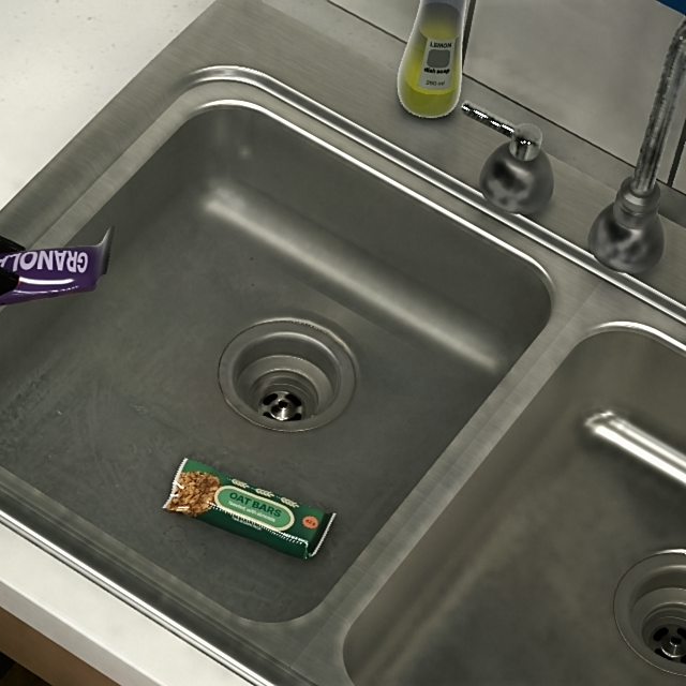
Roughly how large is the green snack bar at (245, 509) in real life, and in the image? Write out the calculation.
Physical span ≈ 12.8 cm
Edges: (173, 482), (323, 539)
Span in pixels = √((323 - 173)² + (539 - 482)²) = 160 px
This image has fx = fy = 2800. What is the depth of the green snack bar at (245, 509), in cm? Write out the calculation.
Depth = focal length × physical span / span in pixels = 2800 × 12.8 / 160 = 224.0 cm
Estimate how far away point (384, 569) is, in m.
2.054
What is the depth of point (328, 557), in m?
2.201
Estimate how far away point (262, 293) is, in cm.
236.2
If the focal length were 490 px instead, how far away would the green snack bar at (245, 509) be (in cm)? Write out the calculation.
Depth = focal length × physical span / span in pixels = 490 × 12.8 / 160 = 39.2 cm
